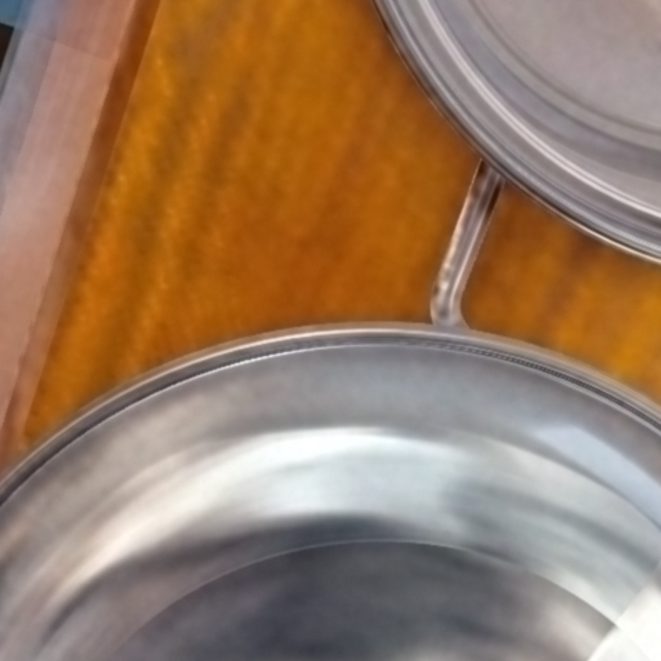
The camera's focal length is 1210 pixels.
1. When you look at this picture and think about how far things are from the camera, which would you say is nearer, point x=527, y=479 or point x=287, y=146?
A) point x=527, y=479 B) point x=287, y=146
A
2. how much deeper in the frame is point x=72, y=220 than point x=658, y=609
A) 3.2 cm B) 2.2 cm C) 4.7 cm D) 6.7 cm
C
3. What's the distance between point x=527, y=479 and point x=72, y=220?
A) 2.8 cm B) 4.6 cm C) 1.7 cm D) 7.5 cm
D
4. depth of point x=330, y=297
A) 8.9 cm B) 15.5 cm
B
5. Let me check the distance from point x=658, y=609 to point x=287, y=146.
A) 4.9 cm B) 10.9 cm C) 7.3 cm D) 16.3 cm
C
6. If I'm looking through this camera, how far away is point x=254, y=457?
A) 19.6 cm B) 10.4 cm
B
